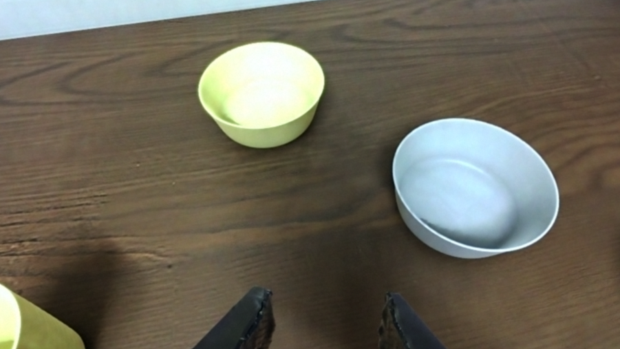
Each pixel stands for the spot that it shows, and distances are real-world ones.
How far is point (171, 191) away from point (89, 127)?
0.14 metres

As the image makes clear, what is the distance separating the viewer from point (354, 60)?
42.0cm

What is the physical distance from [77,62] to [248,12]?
0.743 feet

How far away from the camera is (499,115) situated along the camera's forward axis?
365 mm

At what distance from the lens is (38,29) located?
0.46m

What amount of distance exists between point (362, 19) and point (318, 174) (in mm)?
255

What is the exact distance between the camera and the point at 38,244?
29.6 centimetres

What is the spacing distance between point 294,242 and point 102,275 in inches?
6.16

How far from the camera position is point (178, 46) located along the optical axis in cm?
44.3

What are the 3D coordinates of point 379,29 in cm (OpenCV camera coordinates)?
(9.0, -18.8, 45.3)

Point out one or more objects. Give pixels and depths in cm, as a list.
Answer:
- light gray bowl (468, 186): 31.4 cm
- yellow bowl (247, 106): 37.6 cm

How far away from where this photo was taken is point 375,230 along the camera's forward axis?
11.68 inches

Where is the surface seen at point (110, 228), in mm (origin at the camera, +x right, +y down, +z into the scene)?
(-174, 47, 303)

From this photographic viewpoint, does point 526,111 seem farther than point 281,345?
Yes

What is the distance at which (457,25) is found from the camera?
1.489ft

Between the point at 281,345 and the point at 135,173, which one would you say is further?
the point at 135,173

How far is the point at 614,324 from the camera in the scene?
0.830ft

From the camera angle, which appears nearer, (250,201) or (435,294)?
(435,294)
